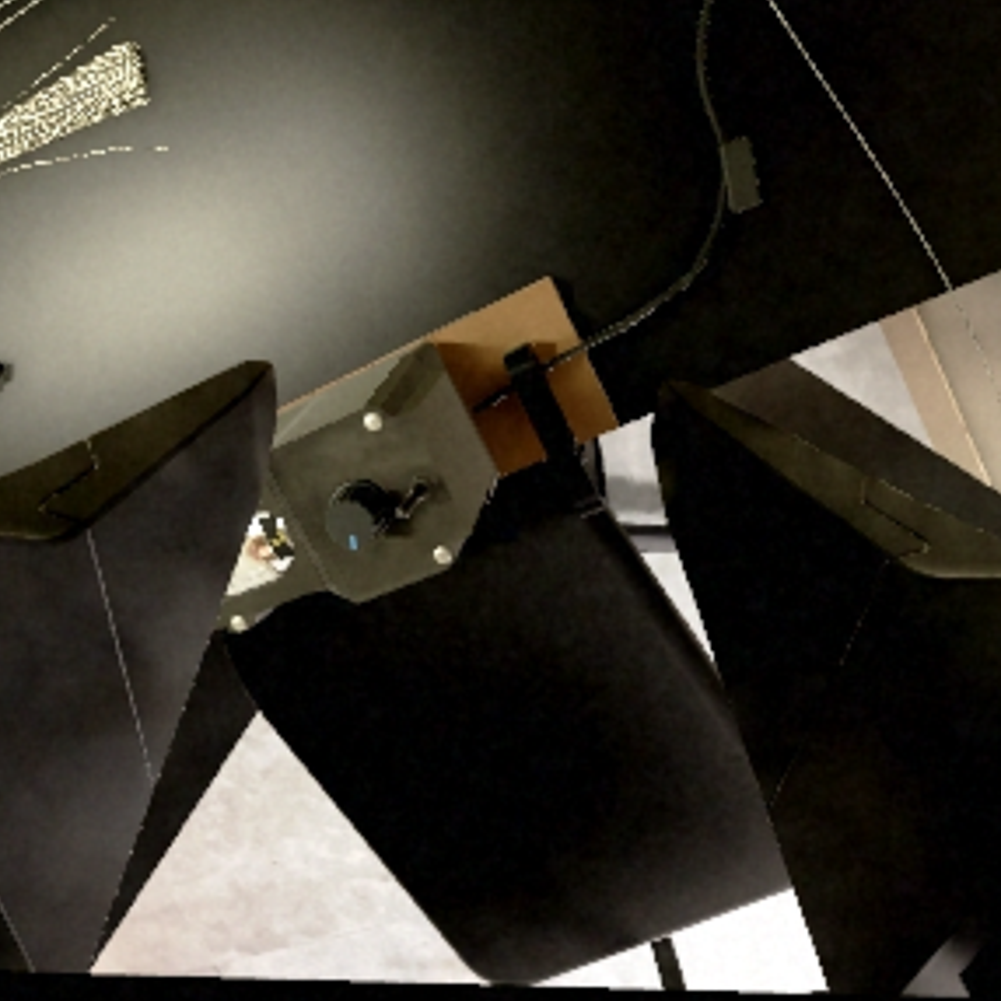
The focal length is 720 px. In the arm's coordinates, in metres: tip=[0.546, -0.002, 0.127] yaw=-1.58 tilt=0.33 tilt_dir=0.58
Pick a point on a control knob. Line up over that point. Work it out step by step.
Control knob: pixel (362, 519)
Going straight down, the gripper lands at: (537, 285)
Gap right in the picture ≈ -0.045 m
Gap up in the picture ≈ -0.070 m
Picture right, in the arm's axes = (cos(yaw), sin(yaw)) = (cos(-1.58), sin(-1.58)) = (-0.009, -1.000)
Picture up, in the arm's axes = (-sin(yaw), cos(yaw)) = (1.000, -0.009)
Move = gap right * picture right + gap up * picture up = -0.045 * (-0.009, -1.000) + (-0.070) * (1.000, -0.009) = (-0.070, 0.046) m
Goal = tip + move = (0.546, -0.002) + (-0.070, 0.046) = (0.476, 0.044) m
Length of the move = sqrt((-0.070)^2 + 0.046^2) = 0.084 m
Lined up before moving (within 0.02 m)? 0.084 >= 0.02, so no
